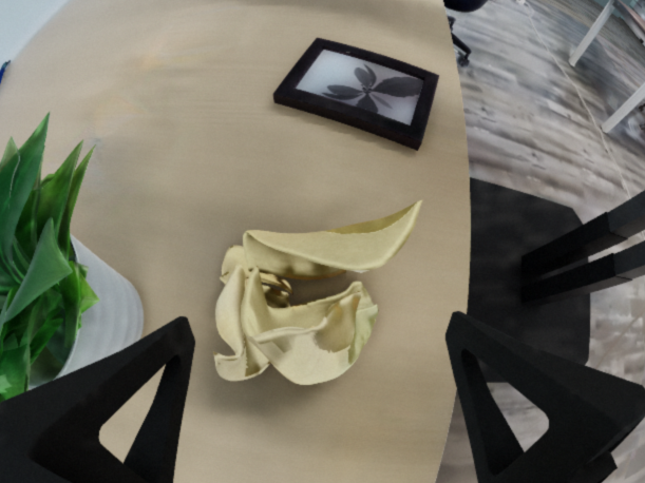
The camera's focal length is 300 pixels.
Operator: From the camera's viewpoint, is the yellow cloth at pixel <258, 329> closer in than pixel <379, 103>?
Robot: yes
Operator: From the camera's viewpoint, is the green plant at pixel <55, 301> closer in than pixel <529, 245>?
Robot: yes
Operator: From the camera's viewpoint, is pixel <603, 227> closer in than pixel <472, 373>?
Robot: no
